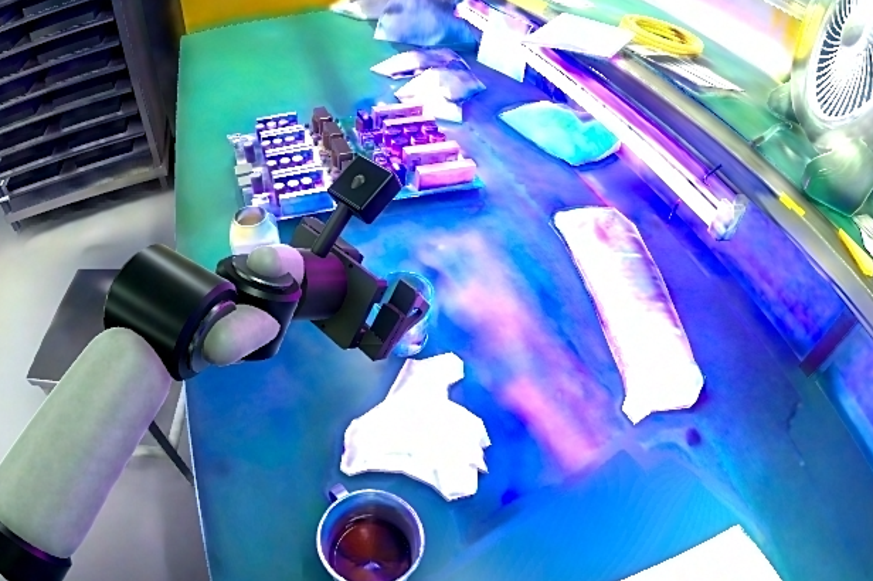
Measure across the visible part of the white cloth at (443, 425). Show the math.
Actual size ≈ 11.8 cm
Opposite edges: (374, 407), (488, 437)
Size in pixels = √((488 − 374)² + (437 − 407)²) = 118 px
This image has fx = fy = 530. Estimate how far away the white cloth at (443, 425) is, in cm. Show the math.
Depth = focal length × actual size ÷ size in pixels = 530 × 11.8 ÷ 118 = 53.0 cm
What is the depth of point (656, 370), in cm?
53.3
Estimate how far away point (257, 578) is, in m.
0.426
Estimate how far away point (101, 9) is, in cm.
155.6
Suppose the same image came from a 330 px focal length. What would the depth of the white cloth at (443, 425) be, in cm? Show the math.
Depth = focal length × actual size ÷ size in pixels = 330 × 11.8 ÷ 118 = 33.0 cm
